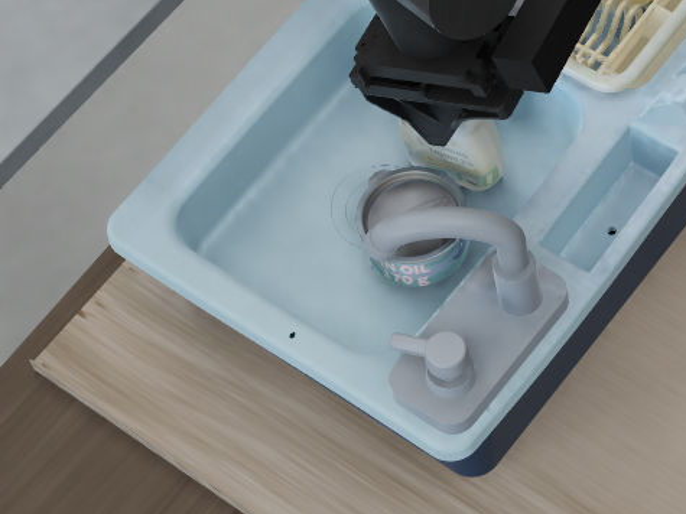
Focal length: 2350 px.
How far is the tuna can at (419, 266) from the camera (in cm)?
139.4
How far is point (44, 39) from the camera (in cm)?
156.2
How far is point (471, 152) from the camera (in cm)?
137.2
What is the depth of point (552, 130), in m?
1.417
